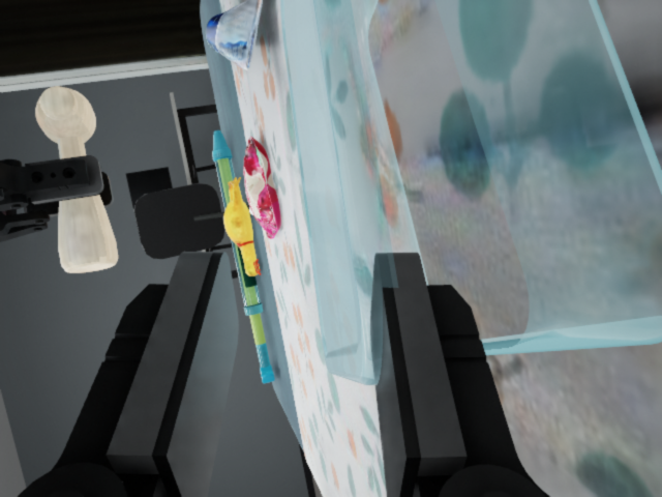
The beige wooden toy at (79, 238) or the point at (414, 285): which one is nearer the camera? point at (414, 285)
So how far away from us is the pink patterned pouch at (262, 177) in this picture? Report lengths in cm. A rough figure will do. 52
Measure the beige wooden toy at (79, 238) to the point at (270, 194), straight line. Report lengths in cm. A rough figure will do. 23
Could you estimate how far the point at (201, 466) is from the camera? Report lengths in cm. A rough figure will do. 7
How far from the point at (431, 217) is the pink patterned pouch at (262, 177)? Report lengths in cm. A rough figure will do. 35
